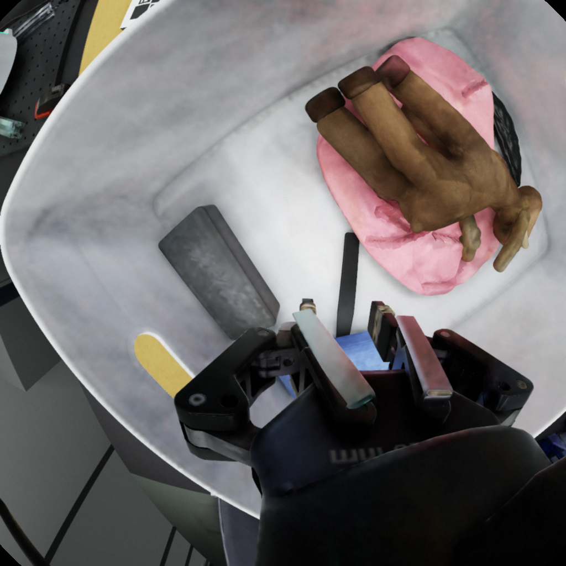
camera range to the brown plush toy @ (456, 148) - 13.9 centimeters
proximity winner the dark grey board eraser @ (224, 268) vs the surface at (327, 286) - The dark grey board eraser @ (224, 268)
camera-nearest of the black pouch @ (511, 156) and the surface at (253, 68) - The surface at (253, 68)
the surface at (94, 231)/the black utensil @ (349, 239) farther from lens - The black utensil @ (349, 239)
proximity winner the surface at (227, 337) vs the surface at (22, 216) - The surface at (22, 216)
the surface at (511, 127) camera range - 15.8 centimeters
